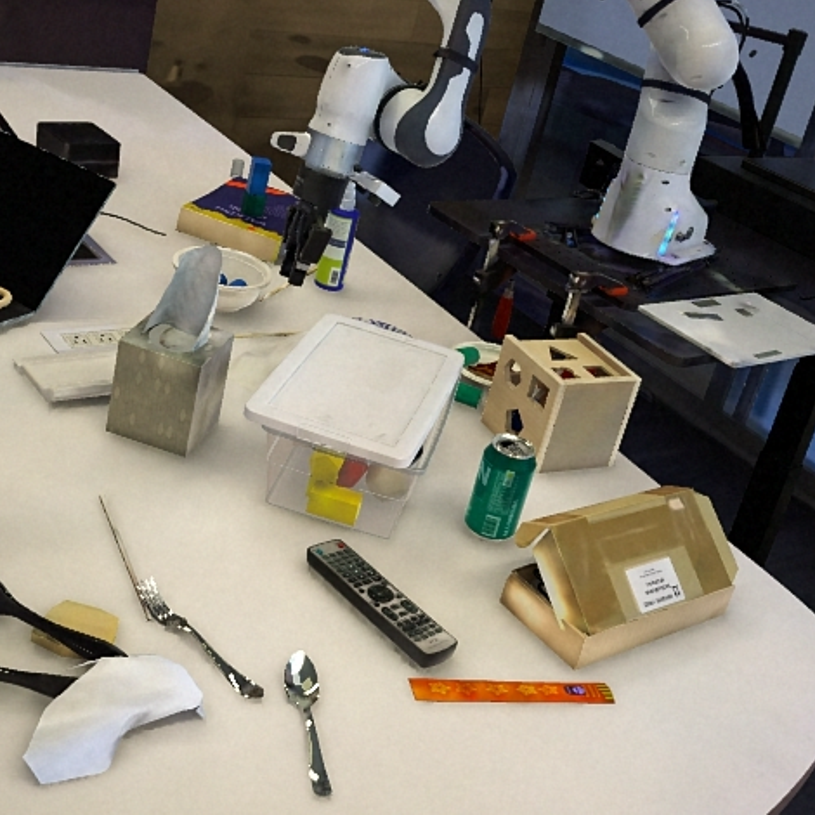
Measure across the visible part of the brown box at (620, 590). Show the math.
Real size ≈ 16.1 cm
Endpoints: (589, 506), (641, 644)
Size in the image = √((641 − 589)² + (644 − 506)²) = 147 px
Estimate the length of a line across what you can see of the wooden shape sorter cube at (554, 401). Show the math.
Real size ≈ 19.6 cm
Endpoints: (491, 383), (627, 422)
Size in the image = √((627 − 491)² + (422 − 383)²) = 141 px
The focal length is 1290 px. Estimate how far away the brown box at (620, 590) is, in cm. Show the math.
Distance = focal length × real size ÷ size in the image = 1290 × 16.1 ÷ 147 = 141.3 cm
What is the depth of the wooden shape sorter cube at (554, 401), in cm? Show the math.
Distance = focal length × real size ÷ size in the image = 1290 × 19.6 ÷ 141 = 179.3 cm
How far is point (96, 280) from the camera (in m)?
1.98
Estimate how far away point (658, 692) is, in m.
1.36
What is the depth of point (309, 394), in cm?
152.8
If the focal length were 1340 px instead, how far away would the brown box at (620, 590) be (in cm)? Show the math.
Distance = focal length × real size ÷ size in the image = 1340 × 16.1 ÷ 147 = 146.8 cm
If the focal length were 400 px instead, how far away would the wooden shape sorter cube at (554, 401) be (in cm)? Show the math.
Distance = focal length × real size ÷ size in the image = 400 × 19.6 ÷ 141 = 55.6 cm
